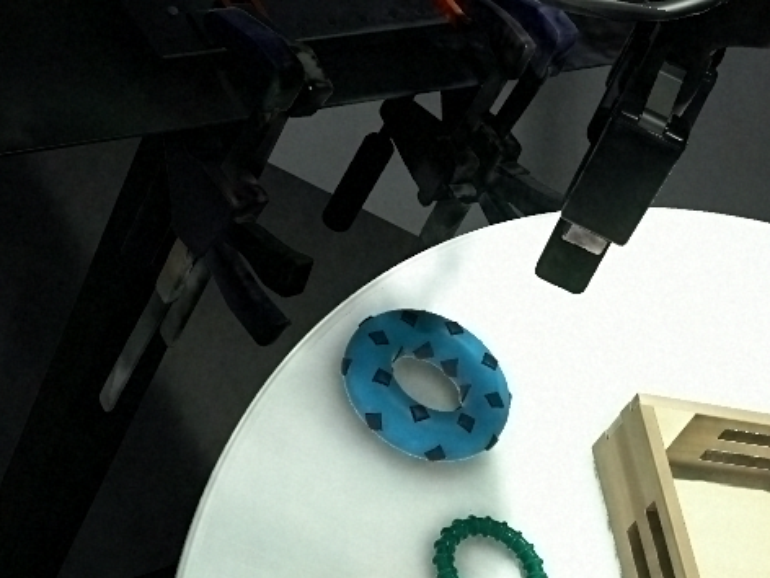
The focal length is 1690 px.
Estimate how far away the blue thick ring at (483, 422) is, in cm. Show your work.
Actual size ≈ 9.6 cm
Edges: (345, 348), (507, 421)
Size in the image = √((507 - 345)² + (421 - 348)²) = 178 px
Depth = focal length · actual size / size in the image = 1690 · 9.6 / 178 = 91.1 cm
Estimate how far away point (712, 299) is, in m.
1.090
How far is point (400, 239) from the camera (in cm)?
264.8
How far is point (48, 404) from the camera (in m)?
1.461
